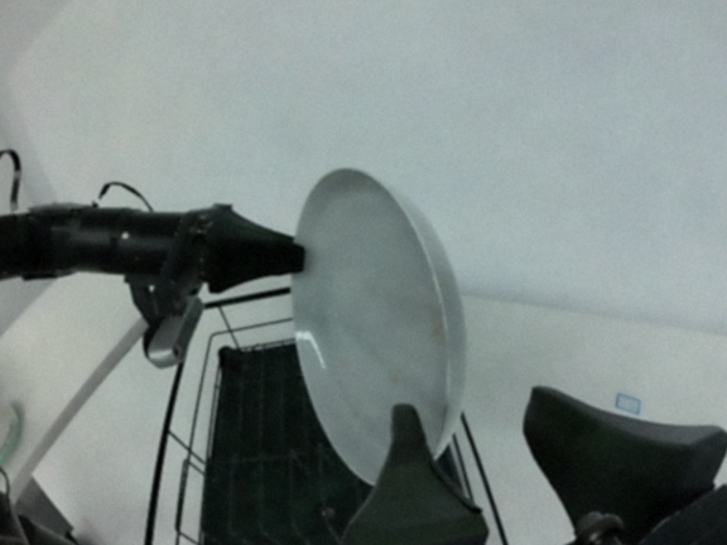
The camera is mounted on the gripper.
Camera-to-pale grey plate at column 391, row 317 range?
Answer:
About 19.2 centimetres.
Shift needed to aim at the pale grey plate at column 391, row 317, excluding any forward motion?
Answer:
Just 1.6 centimetres left and 1.1 centimetres up.
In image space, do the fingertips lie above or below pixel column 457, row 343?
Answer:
The fingertips appear below pixel column 457, row 343 in the image.
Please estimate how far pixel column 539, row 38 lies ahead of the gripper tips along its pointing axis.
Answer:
25.0 centimetres in the pointing direction.
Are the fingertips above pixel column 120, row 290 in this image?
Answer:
No.
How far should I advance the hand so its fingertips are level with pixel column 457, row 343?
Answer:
Approx. 1.9 centimetres.
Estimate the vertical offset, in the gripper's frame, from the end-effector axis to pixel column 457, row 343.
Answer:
2.0 centimetres up in the tool frame.
